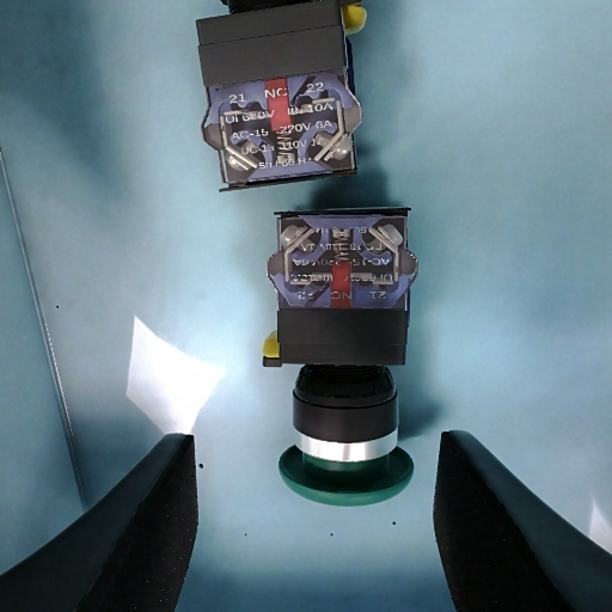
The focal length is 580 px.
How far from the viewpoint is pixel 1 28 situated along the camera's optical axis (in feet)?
0.544

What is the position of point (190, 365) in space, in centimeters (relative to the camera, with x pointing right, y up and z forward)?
(-3.6, -1.9, 18.3)

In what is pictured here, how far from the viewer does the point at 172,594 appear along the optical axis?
10.6 centimetres

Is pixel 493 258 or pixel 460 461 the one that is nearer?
pixel 460 461

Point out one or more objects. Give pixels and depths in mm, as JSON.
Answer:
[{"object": "green button", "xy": [349, 422], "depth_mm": 147}]

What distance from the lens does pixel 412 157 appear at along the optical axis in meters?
0.160

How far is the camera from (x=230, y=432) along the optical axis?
0.187 meters

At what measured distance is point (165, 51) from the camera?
0.163 meters

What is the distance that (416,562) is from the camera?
0.192m

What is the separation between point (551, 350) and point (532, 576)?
10.6cm

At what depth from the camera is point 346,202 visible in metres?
0.166

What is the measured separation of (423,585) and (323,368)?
0.095 meters

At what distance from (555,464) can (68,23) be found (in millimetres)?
192

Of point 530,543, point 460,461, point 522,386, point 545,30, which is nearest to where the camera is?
point 530,543

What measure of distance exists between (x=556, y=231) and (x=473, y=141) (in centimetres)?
3.4

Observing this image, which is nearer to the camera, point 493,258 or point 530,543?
point 530,543

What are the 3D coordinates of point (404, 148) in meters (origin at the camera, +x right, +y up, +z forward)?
(0.027, 0.043, 0.160)

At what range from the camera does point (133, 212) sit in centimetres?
17.5
